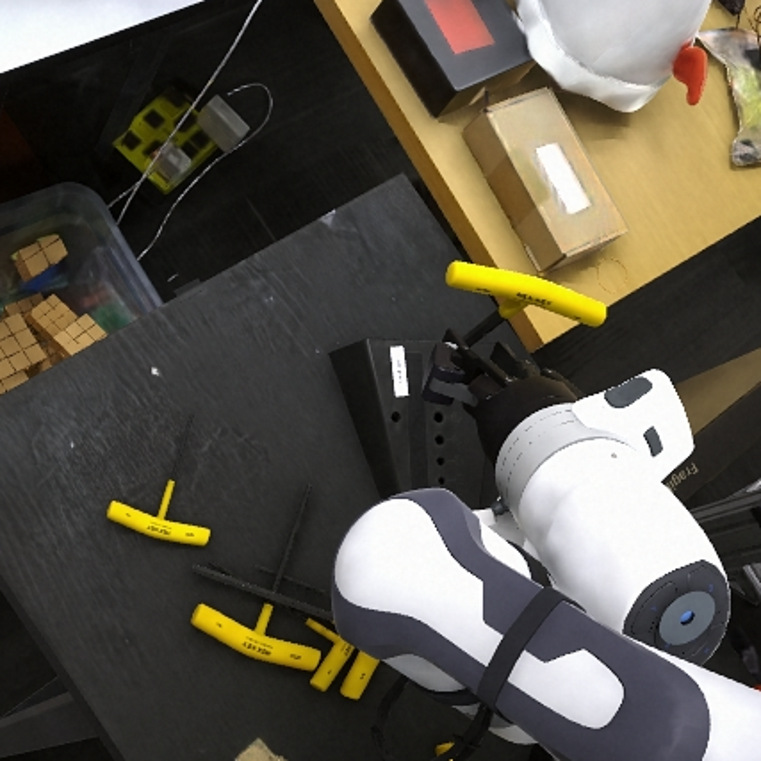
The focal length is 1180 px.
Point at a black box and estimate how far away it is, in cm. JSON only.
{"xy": [467, 47], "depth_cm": 108.9}
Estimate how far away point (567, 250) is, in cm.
107.1
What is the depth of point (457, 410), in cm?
100.2
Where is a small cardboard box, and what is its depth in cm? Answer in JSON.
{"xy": [567, 230], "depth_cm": 107.8}
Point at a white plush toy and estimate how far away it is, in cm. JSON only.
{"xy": [608, 2], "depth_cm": 104.4}
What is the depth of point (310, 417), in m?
0.982
